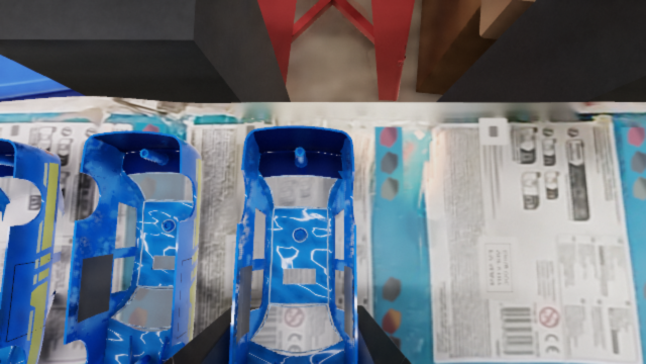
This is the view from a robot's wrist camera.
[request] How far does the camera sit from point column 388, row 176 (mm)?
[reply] I'd say 175 millimetres.
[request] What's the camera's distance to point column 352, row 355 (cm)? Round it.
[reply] It's about 12 centimetres away.
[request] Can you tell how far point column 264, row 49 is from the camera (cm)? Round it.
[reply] I'd estimate 40 centimetres.
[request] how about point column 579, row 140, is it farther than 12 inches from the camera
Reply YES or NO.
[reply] NO.
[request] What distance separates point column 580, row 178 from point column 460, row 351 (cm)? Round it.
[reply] Roughly 12 centimetres in a straight line.
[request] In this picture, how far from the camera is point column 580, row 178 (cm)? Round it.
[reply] It's 17 centimetres away.
